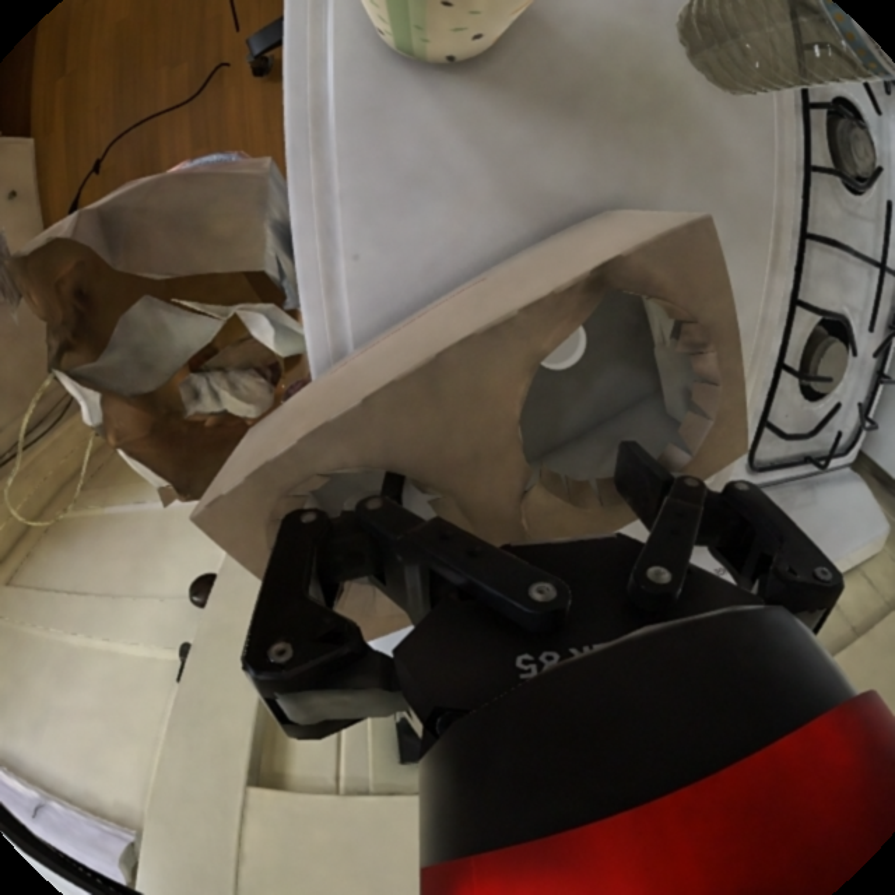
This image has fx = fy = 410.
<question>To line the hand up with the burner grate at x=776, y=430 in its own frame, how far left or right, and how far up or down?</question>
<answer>right: 26.9 centimeters; down: 2.4 centimeters</answer>
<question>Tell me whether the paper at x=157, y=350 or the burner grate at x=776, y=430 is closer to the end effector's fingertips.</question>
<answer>the burner grate</answer>
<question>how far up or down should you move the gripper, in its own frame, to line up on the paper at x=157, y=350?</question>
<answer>up: 3.2 centimeters</answer>
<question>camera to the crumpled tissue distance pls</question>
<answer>38.7 centimeters</answer>
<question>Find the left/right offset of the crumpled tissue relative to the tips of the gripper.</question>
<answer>left: 25.0 centimeters</answer>
